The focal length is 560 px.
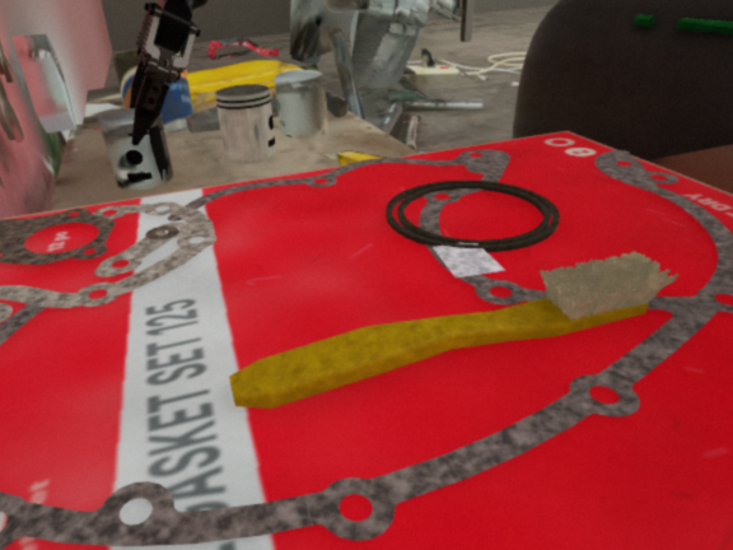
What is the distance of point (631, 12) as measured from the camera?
46.0 cm

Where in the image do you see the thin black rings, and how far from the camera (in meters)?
[410, 224], 0.214 meters

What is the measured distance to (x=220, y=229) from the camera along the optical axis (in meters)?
0.220

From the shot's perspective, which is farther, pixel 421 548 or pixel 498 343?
pixel 498 343

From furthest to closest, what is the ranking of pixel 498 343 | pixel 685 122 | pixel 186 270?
pixel 685 122 > pixel 186 270 > pixel 498 343

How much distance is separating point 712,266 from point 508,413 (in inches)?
3.96

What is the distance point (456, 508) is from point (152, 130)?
48.9 cm

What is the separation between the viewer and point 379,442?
0.123 m

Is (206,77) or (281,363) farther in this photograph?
(206,77)

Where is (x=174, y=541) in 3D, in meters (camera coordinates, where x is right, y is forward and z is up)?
(-0.035, 0.100, -0.049)

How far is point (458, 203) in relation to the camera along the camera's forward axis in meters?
0.237

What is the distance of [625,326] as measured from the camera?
15.9cm

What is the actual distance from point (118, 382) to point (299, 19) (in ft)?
2.987

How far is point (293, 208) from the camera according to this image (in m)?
0.238

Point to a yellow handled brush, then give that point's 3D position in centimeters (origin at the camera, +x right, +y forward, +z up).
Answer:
(602, 290), at (6.1, 15.1, -0.4)

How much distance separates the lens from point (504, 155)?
285mm

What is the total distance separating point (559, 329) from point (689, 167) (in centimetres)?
17.1

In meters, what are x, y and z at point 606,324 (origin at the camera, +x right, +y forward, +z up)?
(0.066, 0.160, -0.013)

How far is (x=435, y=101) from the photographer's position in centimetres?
122.7

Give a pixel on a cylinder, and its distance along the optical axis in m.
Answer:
[237,110], 0.552 m
